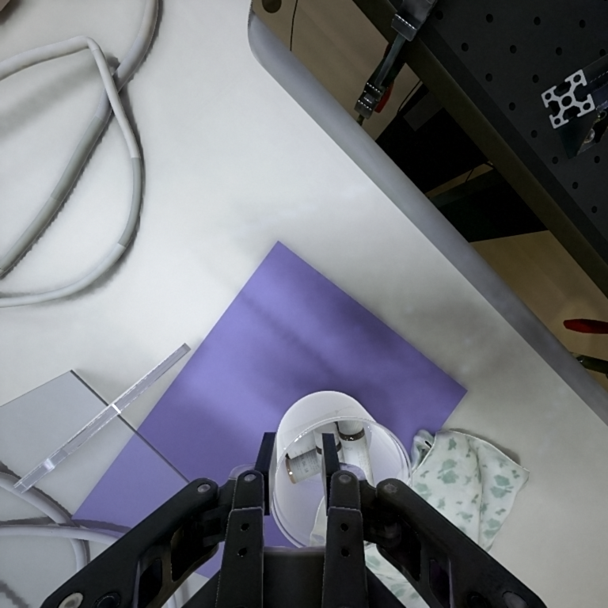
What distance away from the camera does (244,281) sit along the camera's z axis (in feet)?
0.883

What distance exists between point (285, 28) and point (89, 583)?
127.1 cm

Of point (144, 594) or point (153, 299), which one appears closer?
point (144, 594)

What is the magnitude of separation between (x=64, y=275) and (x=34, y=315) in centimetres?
4.3

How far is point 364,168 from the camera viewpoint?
275 millimetres

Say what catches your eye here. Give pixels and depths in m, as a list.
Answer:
- light grey cable [54, 199]: 0.233 m

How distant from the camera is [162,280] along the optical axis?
0.259m

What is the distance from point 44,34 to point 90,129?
8.2 cm

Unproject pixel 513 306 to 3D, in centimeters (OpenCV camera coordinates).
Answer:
(23.2, 0.3, 31.7)

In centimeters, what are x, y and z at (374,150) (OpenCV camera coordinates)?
(7.0, -15.1, 28.1)

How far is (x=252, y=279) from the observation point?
26.7cm

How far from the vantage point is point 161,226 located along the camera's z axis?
10.01 inches

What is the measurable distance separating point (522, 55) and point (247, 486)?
1.169 ft

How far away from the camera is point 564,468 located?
0.343 meters

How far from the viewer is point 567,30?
0.762ft

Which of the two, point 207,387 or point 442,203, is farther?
point 442,203

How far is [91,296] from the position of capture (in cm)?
25.2
